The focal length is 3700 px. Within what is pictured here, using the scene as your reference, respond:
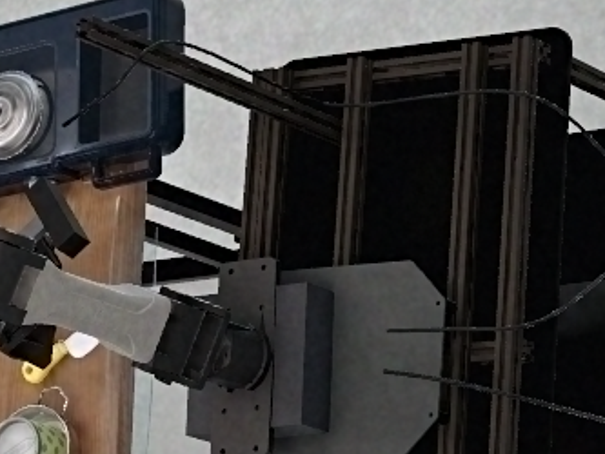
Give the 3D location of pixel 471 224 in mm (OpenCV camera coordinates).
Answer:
(164, -3, 3587)

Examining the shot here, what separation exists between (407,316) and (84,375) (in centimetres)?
37.8

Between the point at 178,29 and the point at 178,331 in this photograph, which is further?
the point at 178,29

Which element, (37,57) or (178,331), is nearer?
(178,331)

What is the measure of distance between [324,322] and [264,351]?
0.067 metres

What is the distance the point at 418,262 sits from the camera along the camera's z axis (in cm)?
364.6

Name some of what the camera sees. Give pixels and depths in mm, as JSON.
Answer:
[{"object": "silver pot lid", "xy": [11, 93], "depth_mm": 3808}]

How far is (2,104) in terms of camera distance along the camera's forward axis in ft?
12.495

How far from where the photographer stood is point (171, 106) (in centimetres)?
373.0

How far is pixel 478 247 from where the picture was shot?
3.607m

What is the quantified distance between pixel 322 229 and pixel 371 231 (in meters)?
0.061

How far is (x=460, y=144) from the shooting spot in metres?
3.599

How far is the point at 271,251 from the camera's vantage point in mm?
3711

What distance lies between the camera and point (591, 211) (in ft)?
12.353

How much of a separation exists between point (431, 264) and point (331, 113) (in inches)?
8.44

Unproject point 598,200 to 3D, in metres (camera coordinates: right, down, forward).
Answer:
(0.302, -0.027, 3.763)

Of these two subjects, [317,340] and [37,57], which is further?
[37,57]

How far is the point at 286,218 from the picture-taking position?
3757 mm
